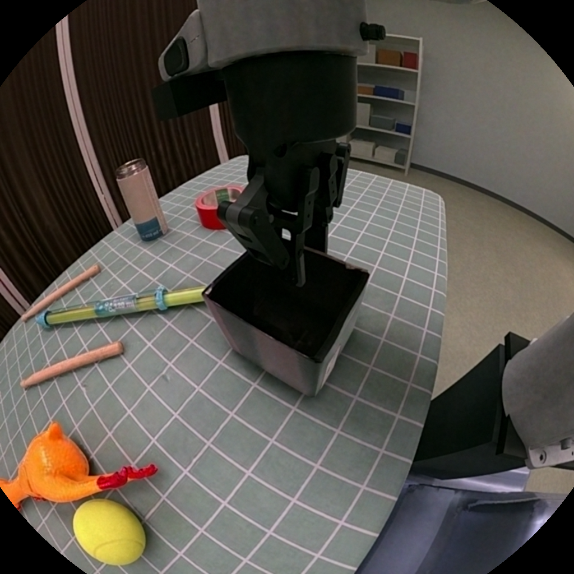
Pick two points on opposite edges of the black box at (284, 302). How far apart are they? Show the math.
Physical size ~ 12.5 cm
Opposite edges: (225, 269), (348, 338)
Size in the image = sqrt((348 - 225)**2 + (338 - 269)**2) = 141 px
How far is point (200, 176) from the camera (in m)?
0.659
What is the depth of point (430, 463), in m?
0.287
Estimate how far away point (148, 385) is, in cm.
22.4
